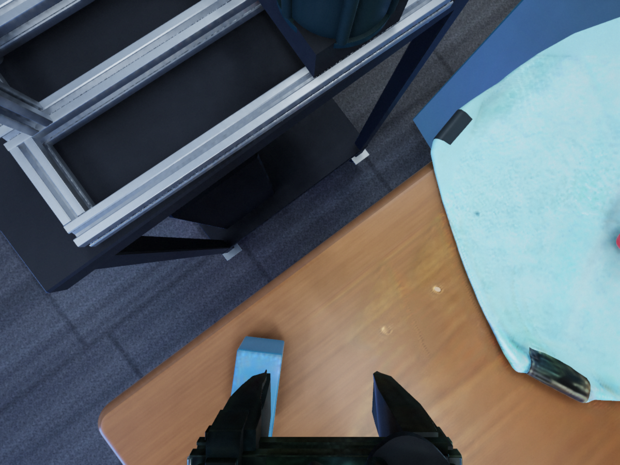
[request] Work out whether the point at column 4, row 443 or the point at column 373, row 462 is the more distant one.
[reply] point at column 4, row 443
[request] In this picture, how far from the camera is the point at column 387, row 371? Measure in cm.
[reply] 21.6
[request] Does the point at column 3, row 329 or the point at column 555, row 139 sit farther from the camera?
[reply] point at column 3, row 329
